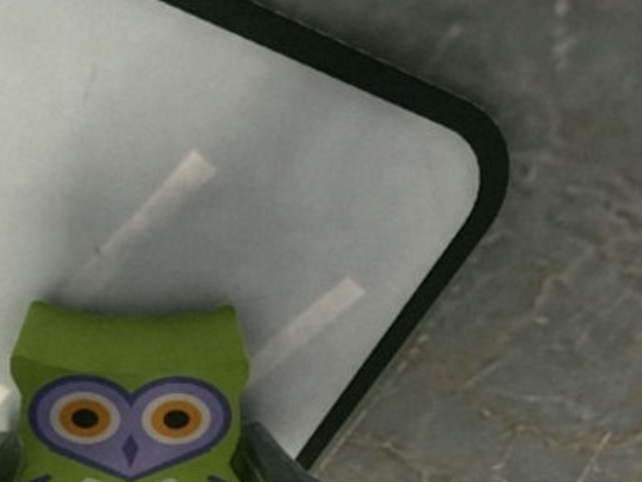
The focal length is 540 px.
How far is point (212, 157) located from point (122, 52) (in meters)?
0.026

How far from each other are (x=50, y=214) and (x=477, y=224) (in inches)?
3.64

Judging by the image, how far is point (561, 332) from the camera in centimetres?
16.0

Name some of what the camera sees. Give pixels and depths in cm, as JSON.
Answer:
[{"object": "green owl toy block", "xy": [157, 386], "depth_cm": 10.4}]

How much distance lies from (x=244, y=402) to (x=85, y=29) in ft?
0.315

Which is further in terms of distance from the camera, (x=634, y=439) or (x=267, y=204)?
(x=634, y=439)

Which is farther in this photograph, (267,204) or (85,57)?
(267,204)

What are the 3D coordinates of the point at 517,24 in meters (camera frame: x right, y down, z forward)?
(0.032, -0.039, 0.122)

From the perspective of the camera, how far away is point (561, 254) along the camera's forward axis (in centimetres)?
14.9

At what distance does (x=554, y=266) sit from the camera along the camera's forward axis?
0.150 metres

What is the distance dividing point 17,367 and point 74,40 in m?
0.063

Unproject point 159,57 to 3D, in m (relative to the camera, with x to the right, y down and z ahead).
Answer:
(-0.032, -0.034, 0.101)

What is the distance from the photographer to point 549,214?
5.63 inches

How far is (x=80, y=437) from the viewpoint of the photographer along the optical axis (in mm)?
104

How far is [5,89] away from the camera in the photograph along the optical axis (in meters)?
0.094

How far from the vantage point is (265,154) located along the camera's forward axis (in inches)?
4.49

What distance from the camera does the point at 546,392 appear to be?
0.555ft
